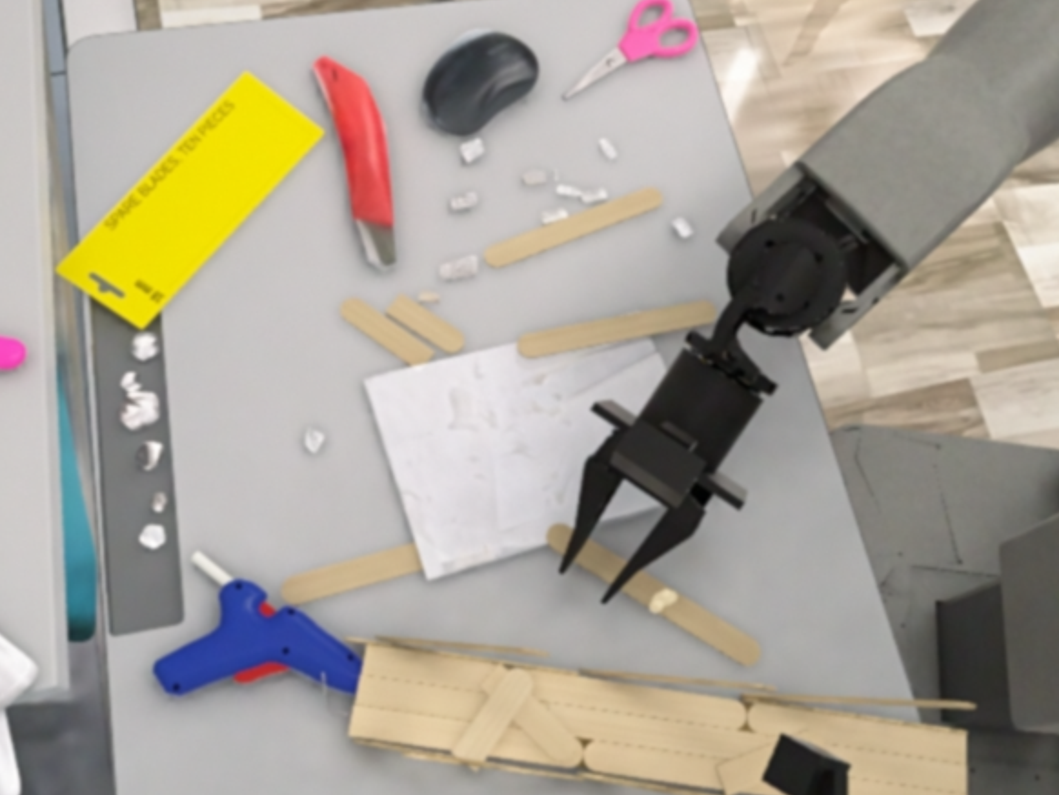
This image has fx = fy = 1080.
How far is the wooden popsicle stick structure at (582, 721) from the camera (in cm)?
68.6
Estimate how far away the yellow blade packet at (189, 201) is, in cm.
83.8
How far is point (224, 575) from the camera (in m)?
0.684
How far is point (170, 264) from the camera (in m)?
0.781
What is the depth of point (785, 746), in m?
0.510
